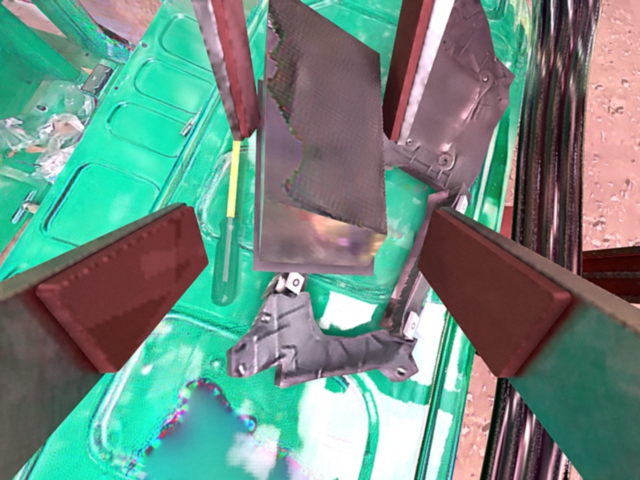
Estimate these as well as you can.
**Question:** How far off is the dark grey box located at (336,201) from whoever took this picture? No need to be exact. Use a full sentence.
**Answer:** Relative to the camera, the dark grey box located at (336,201) sits at a depth of 6 centimetres.

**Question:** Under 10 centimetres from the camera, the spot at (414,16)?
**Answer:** yep

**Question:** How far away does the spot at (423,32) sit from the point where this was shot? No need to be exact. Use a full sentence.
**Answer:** The spot at (423,32) sits 6 centimetres from the camera.

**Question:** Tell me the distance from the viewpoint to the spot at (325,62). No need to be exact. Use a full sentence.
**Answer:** The distance from the camera to the spot at (325,62) is 7 centimetres.

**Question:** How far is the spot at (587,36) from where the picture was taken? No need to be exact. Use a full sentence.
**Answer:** The depth of the spot at (587,36) is 23 centimetres.

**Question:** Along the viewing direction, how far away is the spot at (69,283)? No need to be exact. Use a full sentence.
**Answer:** From the lens, the spot at (69,283) is about 4 centimetres away.

